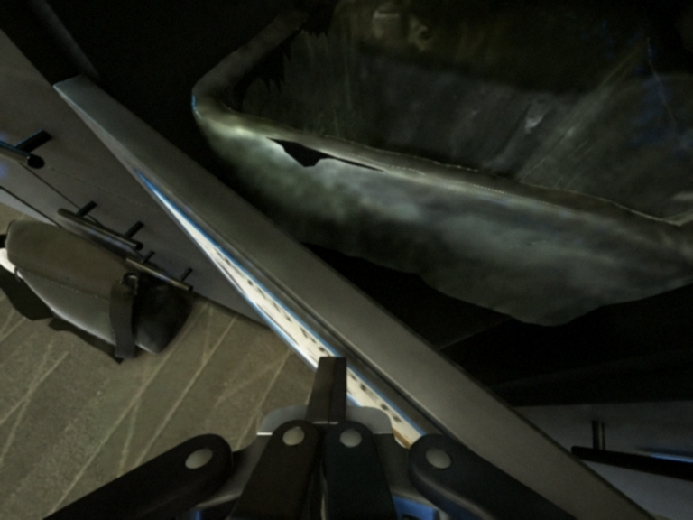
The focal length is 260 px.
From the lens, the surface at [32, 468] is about 0.612 meters away.
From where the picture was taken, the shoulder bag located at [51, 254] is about 0.600 meters away.
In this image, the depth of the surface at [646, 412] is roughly 0.205 meters.
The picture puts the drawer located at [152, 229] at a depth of 0.382 meters.
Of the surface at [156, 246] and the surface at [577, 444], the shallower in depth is the surface at [577, 444].
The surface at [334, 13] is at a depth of 0.340 meters.
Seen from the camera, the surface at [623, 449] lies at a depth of 0.297 meters.
